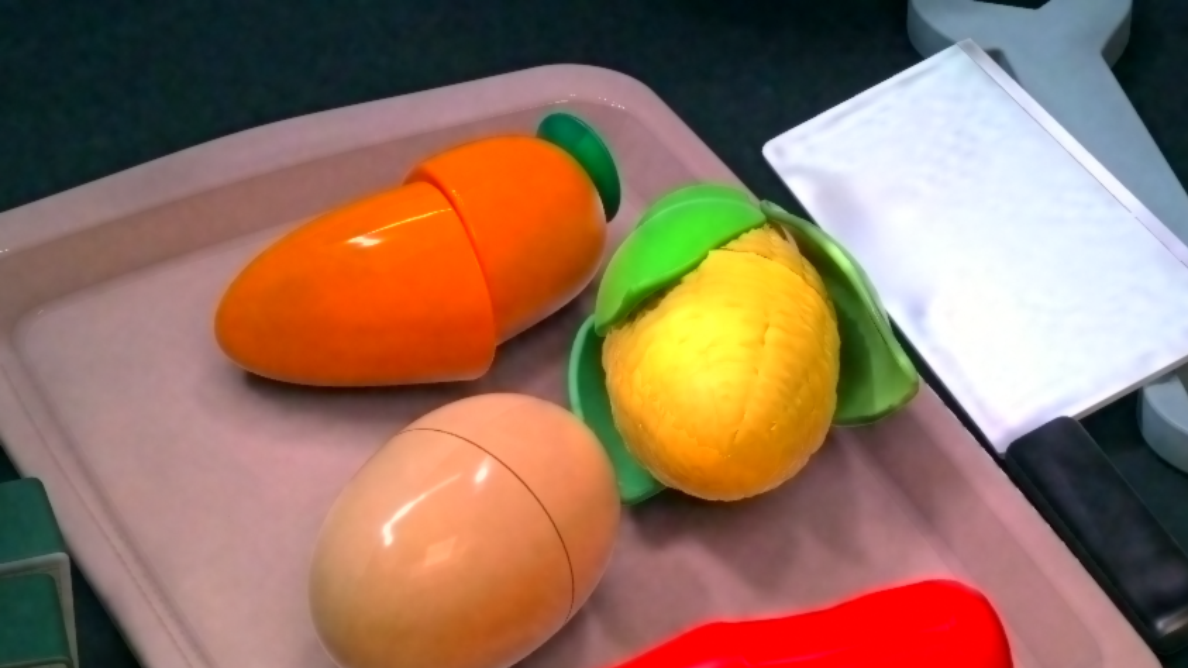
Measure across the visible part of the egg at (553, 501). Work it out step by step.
Actual span ≈ 3.6 cm
Edge pixels: (464, 399), (608, 563)
Span in the image = √((608 − 464)² + (563 − 399)²) = 218 px
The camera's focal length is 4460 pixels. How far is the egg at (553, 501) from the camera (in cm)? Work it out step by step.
Distance from the camera = focal length × actual span ÷ span in the image = 4460 × 3.6 ÷ 218 = 73.7 cm
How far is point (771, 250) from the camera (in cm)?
76.8
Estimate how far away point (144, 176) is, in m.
0.831
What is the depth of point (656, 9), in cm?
90.0
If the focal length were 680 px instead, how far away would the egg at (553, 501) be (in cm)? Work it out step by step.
Distance from the camera = focal length × actual span ÷ span in the image = 680 × 3.6 ÷ 218 = 11.2 cm
